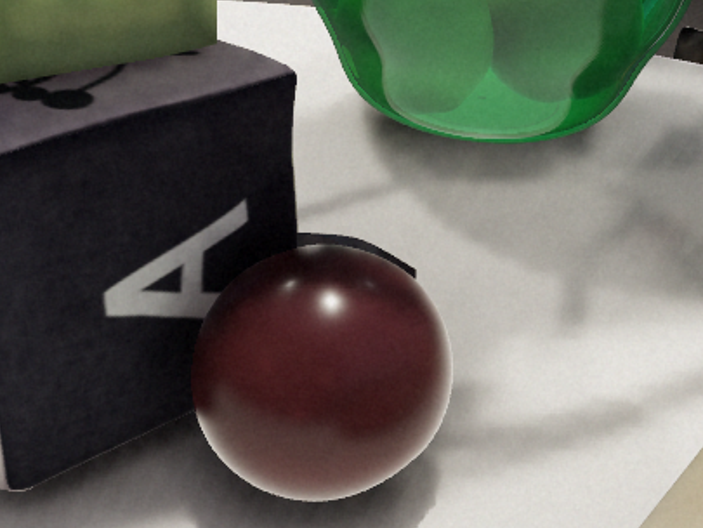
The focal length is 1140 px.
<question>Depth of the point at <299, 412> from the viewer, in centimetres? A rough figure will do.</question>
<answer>22 centimeters.</answer>
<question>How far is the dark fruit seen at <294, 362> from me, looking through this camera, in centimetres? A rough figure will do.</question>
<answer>22 centimeters.</answer>
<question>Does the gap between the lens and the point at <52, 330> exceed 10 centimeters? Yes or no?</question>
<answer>Yes.</answer>
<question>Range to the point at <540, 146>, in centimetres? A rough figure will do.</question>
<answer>40 centimeters.</answer>
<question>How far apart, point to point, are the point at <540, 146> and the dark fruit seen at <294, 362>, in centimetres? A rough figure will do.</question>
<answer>21 centimeters.</answer>
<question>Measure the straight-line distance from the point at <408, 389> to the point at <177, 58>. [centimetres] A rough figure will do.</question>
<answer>9 centimeters.</answer>
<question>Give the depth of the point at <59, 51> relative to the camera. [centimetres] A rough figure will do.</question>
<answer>24 centimeters.</answer>
